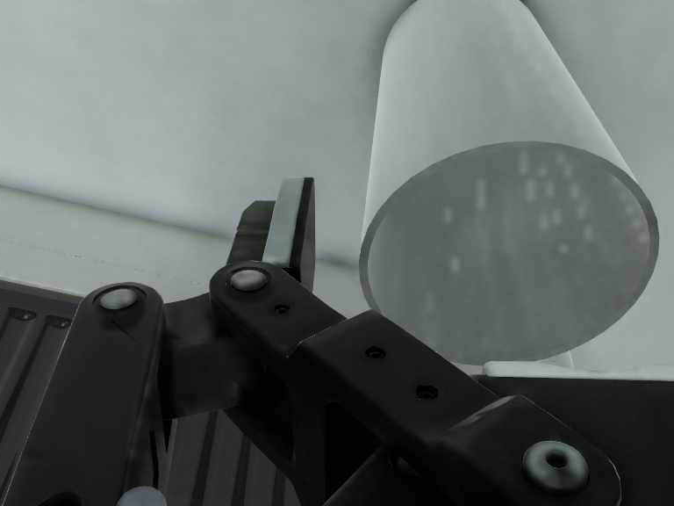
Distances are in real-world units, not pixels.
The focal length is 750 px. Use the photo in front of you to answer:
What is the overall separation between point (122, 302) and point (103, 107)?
168 millimetres

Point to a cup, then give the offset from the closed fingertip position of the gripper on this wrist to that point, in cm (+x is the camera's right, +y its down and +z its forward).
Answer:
(519, 248), offset (1.4, 1.1, 4.1)

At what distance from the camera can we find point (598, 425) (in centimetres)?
9.1

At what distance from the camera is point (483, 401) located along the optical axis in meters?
0.085

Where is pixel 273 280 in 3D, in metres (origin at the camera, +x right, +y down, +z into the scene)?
(-0.010, 0.004, 0.115)

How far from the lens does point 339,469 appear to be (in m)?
0.102

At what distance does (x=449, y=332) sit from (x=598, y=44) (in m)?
0.113

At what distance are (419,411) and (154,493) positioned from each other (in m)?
0.030

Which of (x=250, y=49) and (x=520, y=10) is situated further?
(x=250, y=49)

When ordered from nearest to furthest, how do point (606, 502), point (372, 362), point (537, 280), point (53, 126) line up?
point (606, 502) < point (372, 362) < point (537, 280) < point (53, 126)

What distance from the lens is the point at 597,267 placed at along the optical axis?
187 mm

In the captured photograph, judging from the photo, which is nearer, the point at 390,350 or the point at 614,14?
the point at 390,350

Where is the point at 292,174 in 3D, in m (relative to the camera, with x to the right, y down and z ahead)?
(-0.016, -0.029, 0.275)

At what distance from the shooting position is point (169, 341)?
0.112 meters

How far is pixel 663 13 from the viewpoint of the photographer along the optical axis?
232 millimetres

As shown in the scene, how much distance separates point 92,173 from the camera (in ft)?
0.910

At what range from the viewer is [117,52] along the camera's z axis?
9.70 inches

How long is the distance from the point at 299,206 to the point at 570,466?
0.261ft
